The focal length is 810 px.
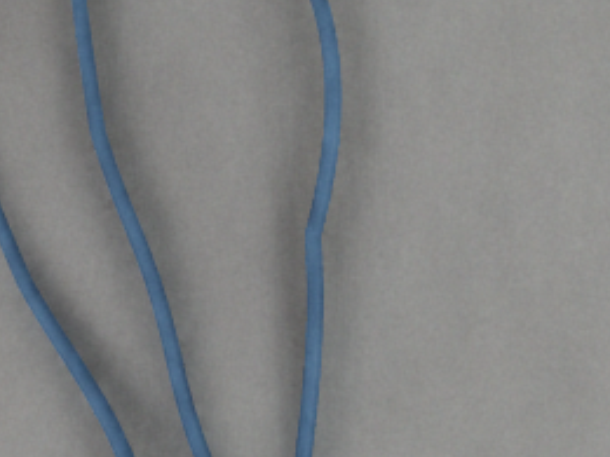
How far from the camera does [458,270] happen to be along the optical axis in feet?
0.463

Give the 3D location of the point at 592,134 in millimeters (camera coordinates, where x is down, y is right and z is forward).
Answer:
(-16, 49, 146)

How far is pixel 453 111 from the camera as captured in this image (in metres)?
0.148

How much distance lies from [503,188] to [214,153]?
0.051 metres

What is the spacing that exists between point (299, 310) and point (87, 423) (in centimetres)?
4.2

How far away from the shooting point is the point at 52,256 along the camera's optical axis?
0.478 feet

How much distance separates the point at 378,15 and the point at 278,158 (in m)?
0.032

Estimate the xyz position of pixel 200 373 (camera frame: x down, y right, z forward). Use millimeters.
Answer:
(25, -18, 139)

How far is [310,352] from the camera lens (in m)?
0.133

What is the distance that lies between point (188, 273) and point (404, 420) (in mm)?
45

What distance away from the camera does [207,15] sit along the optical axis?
15.6 cm

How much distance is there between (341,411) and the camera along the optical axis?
0.447 feet

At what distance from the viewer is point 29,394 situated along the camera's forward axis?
0.458 ft

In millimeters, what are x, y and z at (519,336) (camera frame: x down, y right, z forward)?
(18, 36, 138)

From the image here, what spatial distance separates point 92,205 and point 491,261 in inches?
2.82

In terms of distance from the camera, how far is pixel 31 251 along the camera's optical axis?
0.479 ft

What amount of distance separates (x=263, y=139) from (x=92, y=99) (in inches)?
1.25

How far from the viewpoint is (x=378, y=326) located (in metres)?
0.139
